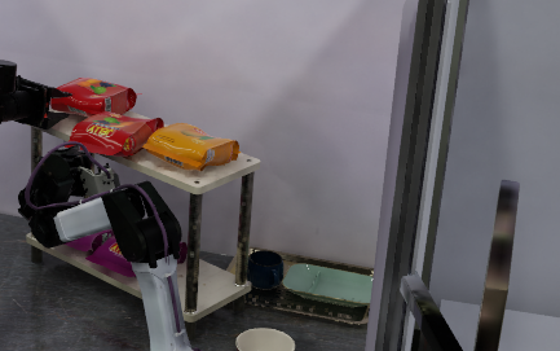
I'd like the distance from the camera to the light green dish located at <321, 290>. 8.7 feet
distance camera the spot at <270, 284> 8.6 feet
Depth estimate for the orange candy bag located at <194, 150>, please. 7.5 feet
